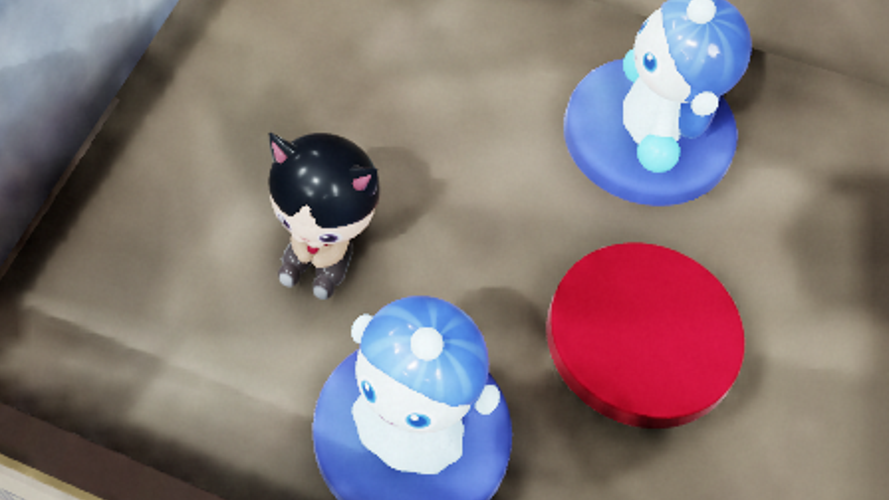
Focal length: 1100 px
To grasp the blue hatted figurine located at (655, 129), the gripper must open about 5.4 cm.
